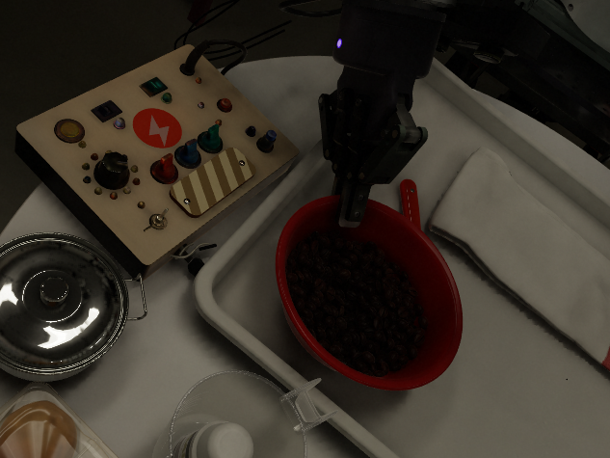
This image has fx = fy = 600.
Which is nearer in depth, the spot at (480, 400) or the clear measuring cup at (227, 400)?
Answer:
clear measuring cup at (227, 400)
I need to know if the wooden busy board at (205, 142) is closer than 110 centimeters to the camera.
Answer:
Yes.
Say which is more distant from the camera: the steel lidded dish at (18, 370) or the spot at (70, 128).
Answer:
spot at (70, 128)
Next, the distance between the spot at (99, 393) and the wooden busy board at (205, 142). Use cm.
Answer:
21.9
